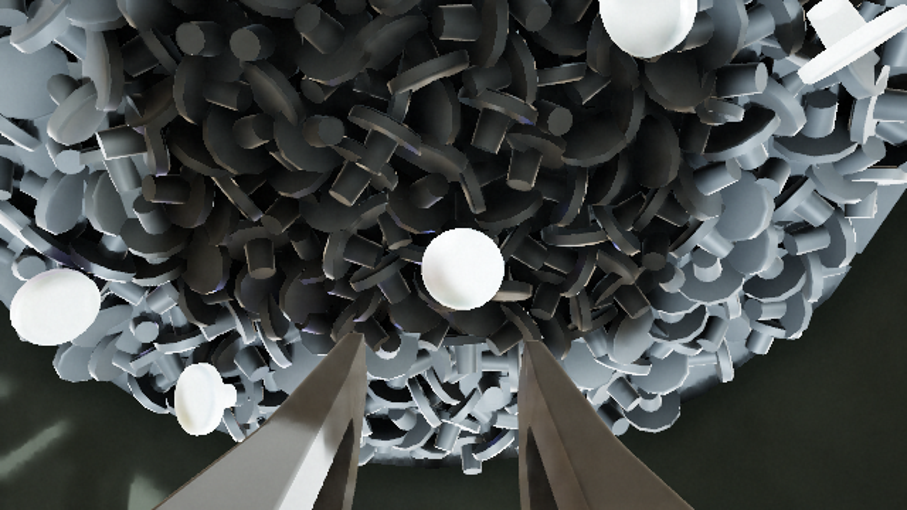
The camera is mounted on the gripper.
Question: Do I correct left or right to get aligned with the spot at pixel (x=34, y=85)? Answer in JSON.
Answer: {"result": "left"}

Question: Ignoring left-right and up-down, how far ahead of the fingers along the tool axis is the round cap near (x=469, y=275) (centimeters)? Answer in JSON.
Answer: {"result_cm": 1.2}

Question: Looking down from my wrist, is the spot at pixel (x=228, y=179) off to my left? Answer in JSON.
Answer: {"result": true}

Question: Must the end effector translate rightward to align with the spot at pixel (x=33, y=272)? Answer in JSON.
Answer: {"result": false}

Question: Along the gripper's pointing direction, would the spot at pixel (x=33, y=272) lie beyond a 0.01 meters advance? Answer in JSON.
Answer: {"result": true}

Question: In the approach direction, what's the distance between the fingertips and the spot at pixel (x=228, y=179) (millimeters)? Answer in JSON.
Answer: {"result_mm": 23}

